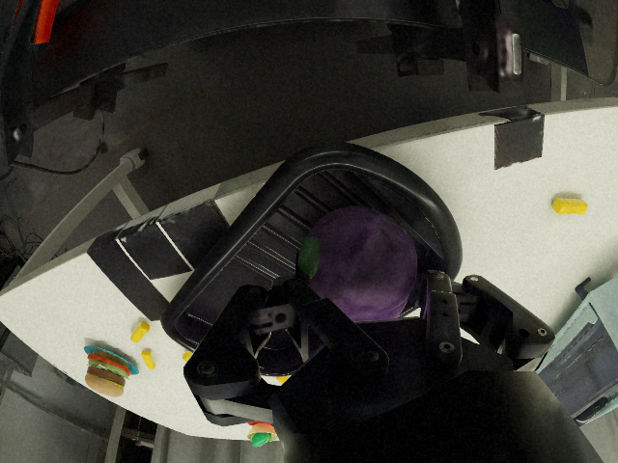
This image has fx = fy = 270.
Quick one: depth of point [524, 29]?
about 9.2 centimeters
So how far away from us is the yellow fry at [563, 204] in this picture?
about 15.8 centimeters
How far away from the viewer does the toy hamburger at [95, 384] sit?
about 26.2 centimeters
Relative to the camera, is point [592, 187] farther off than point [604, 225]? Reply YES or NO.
NO
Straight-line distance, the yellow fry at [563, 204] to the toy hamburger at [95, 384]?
about 59.2 centimeters
